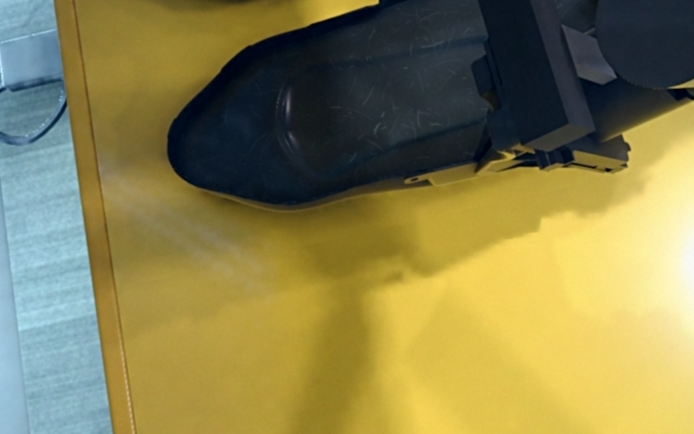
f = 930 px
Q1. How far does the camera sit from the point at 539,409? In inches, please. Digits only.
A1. 24.1

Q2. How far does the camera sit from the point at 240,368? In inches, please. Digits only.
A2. 25.3

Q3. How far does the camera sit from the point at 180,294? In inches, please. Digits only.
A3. 25.9

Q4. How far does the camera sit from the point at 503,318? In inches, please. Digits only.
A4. 24.7

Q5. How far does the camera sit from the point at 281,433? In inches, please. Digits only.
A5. 24.8

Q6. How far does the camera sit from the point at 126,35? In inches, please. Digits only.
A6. 27.8

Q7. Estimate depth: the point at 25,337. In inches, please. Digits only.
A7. 57.1

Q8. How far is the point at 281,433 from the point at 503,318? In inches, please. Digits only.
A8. 6.6

